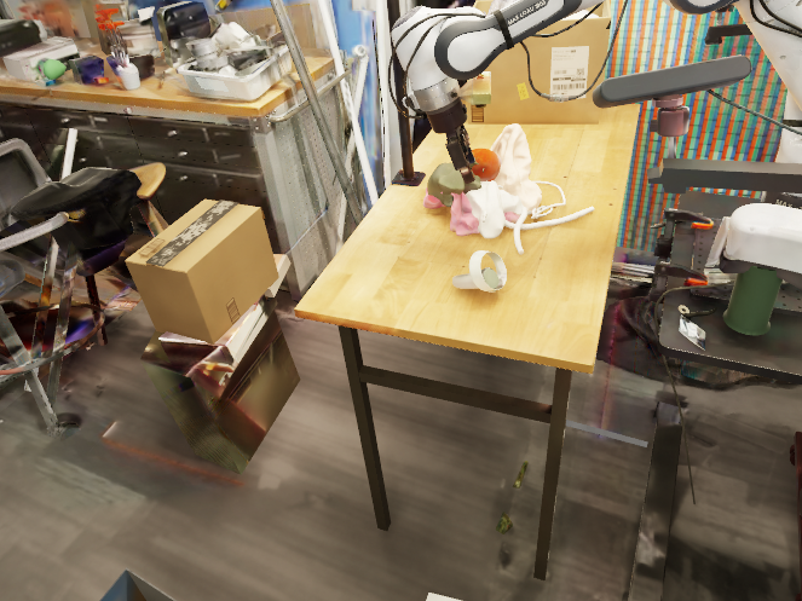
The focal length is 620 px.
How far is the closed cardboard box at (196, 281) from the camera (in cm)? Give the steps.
Physical size ≈ 41.3 cm
Edge pixels: (150, 317), (265, 228)
Apparent size = √((265 − 150)² + (317 − 228)²) = 145 px
Distance = focal length × physical size / apparent size = 620 × 41.3 / 145 = 176.6 cm
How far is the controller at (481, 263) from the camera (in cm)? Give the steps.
Physical size ≈ 7.3 cm
Edge pixels: (478, 287), (483, 250)
Apparent size = √((483 − 478)² + (287 − 250)²) = 37 px
Distance = focal length × physical size / apparent size = 620 × 7.3 / 37 = 122.3 cm
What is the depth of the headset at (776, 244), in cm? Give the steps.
Physical size ≈ 11.1 cm
Edge pixels: (771, 269), (785, 206)
Apparent size = √((785 − 771)² + (269 − 206)²) = 65 px
Distance = focal length × physical size / apparent size = 620 × 11.1 / 65 = 105.9 cm
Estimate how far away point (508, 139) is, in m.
1.52
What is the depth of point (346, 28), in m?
2.55
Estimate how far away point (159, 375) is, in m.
1.86
